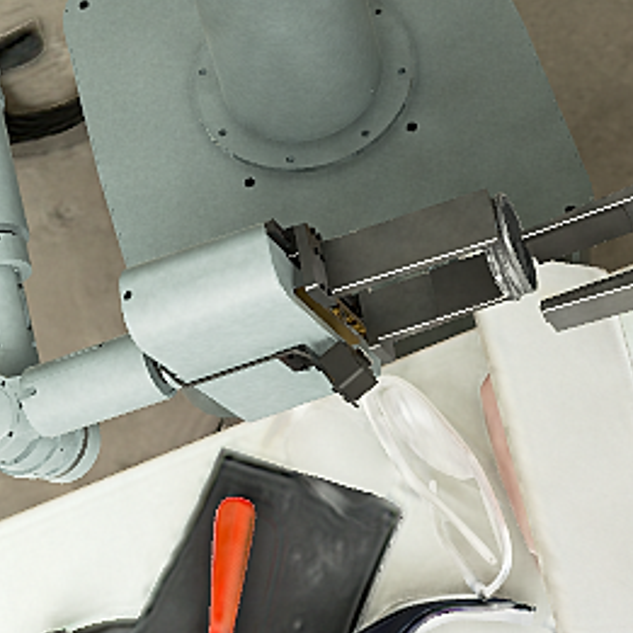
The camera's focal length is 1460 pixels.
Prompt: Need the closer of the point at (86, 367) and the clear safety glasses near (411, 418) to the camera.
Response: Closer: the point at (86, 367)

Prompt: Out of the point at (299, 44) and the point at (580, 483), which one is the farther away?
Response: The point at (299, 44) is farther.

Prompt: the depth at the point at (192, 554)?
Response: 98.2 cm from the camera.

